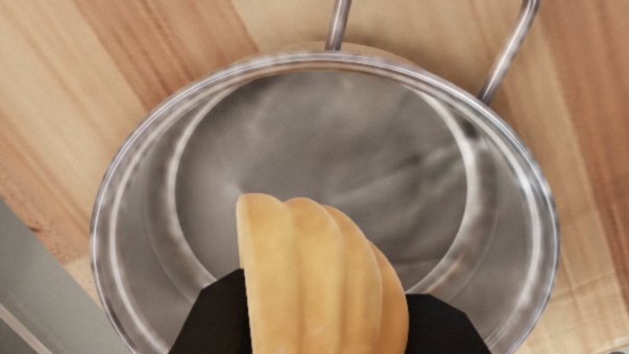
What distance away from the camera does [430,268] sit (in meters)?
0.155

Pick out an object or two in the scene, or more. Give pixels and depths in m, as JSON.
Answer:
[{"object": "orange food", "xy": [313, 306], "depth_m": 0.078}]

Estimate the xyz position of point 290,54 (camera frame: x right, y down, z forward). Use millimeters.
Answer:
(-4, -21, 96)

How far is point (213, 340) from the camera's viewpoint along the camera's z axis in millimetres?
87

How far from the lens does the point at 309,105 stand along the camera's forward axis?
131 millimetres

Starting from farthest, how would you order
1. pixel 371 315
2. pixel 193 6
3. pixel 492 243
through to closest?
pixel 492 243
pixel 193 6
pixel 371 315

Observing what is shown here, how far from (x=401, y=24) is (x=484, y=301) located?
70 mm

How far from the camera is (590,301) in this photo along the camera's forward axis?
164mm

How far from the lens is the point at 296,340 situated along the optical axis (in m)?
0.075

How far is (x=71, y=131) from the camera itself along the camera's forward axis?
0.135 meters

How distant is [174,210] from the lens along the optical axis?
0.145 metres

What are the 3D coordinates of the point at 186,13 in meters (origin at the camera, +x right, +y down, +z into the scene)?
(-0.028, -0.036, 0.122)

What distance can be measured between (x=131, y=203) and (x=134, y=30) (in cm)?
3.8

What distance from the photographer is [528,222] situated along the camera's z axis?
11.9 centimetres

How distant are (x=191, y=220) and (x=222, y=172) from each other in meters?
0.017

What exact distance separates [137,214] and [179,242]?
0.021 metres

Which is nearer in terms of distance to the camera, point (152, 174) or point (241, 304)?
point (241, 304)
